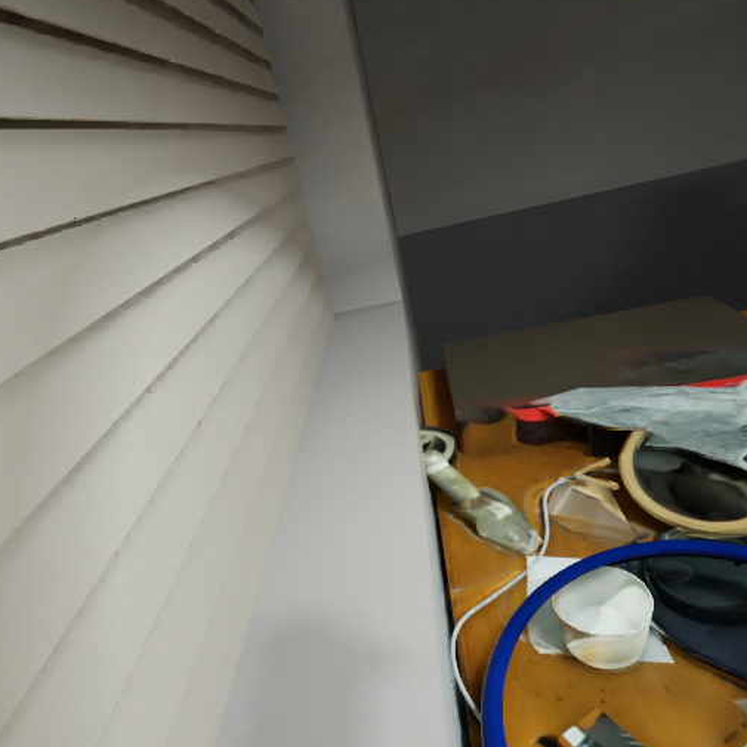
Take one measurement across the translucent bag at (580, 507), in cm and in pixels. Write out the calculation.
Physical size ≈ 6.9 cm
Edges: (547, 501), (623, 515)
Size in pixels = √((623 − 547)² + (515 − 501)²) = 77 px
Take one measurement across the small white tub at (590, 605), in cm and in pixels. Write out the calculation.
Physical size ≈ 6.6 cm
Edges: (565, 640), (652, 597)
Size in pixels = √((652 − 565)² + (640 − 597)²) = 97 px
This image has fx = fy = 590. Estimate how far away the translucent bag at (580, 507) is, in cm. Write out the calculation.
Depth = focal length × physical size / size in pixels = 590 × 6.9 / 77 = 52.9 cm
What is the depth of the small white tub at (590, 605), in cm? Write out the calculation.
Depth = focal length × physical size / size in pixels = 590 × 6.6 / 97 = 40.1 cm
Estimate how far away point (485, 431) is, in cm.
67.1
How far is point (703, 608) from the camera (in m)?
0.405
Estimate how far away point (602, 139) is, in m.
1.775
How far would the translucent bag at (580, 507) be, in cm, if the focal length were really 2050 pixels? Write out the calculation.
Depth = focal length × physical size / size in pixels = 2050 × 6.9 / 77 = 183.7 cm
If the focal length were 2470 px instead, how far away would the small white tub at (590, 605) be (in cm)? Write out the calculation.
Depth = focal length × physical size / size in pixels = 2470 × 6.6 / 97 = 168.1 cm
